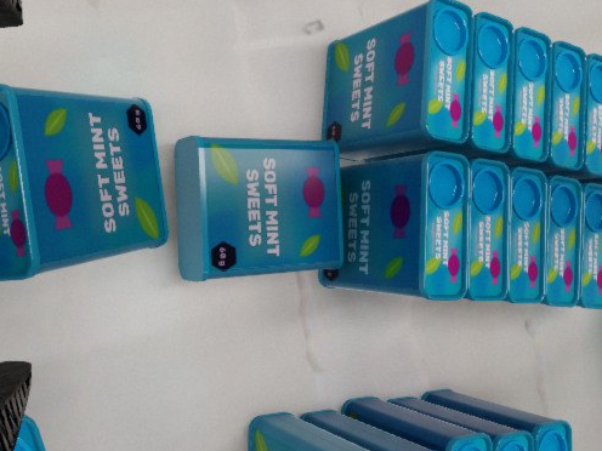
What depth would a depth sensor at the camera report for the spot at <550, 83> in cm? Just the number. 42.9
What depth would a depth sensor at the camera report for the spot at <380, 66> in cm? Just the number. 40.4
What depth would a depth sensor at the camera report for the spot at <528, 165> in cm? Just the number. 44.5
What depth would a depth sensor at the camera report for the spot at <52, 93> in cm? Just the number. 28.3
